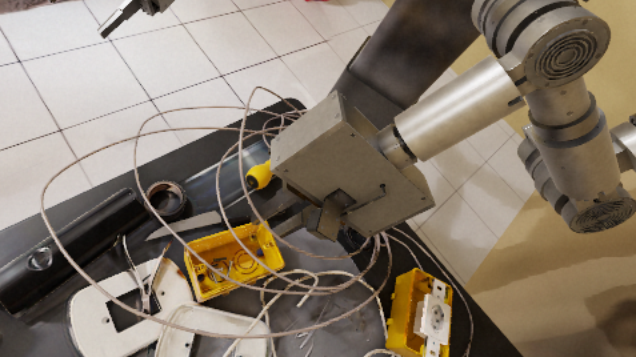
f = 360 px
Measured from the camera, the white cover plate at [90, 340] is 34.8 cm away.
As for the black case at [30, 269] and the black tape roll at [172, 213], the farther away is the black tape roll.
The distance between the lens and pixel [407, 305] is 48.0 cm.
The camera sees pixel [427, 329] at a depth of 46.5 cm.
In this image, the depth of pixel [3, 315] is roughly 33.0 cm.
In the real scene, the black tape roll at [172, 213] and the black case at [30, 269] are separated by 15.3 cm, point to point.
For pixel [403, 181] versus pixel [572, 67], the deeper object is pixel [403, 181].
